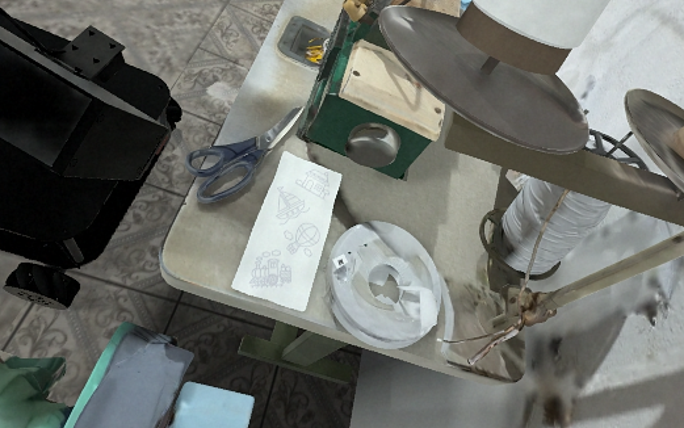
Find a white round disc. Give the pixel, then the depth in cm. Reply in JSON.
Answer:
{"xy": [382, 240], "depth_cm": 55.6}

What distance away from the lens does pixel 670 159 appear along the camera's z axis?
24.8cm

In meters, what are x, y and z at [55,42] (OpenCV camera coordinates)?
(-0.778, -0.467, 1.121)

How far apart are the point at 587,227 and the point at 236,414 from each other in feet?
1.557

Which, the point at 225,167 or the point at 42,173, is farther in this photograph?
the point at 42,173

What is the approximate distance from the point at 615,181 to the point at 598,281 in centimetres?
20.5

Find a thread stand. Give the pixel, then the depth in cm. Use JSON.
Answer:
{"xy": [548, 114], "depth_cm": 24.2}

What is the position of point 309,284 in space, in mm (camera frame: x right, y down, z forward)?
(-41, 88, 509)

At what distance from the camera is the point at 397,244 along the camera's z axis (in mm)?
563

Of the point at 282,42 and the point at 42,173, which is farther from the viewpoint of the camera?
the point at 42,173

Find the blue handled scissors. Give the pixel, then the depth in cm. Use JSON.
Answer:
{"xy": [269, 138], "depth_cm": 58.1}

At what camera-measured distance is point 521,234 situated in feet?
1.681

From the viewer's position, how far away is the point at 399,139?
53.9 cm

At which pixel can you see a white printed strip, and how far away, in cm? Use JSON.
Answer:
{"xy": [280, 226], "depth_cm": 53.2}

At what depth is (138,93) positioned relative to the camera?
44.63 inches

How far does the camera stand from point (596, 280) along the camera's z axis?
16.67 inches

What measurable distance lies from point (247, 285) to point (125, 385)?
0.174 meters

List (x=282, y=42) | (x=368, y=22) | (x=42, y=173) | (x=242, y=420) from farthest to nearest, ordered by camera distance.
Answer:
(x=42, y=173) > (x=282, y=42) > (x=368, y=22) > (x=242, y=420)

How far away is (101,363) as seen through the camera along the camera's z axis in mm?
481

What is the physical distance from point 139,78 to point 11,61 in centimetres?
108.2

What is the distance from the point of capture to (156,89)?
1.159 m
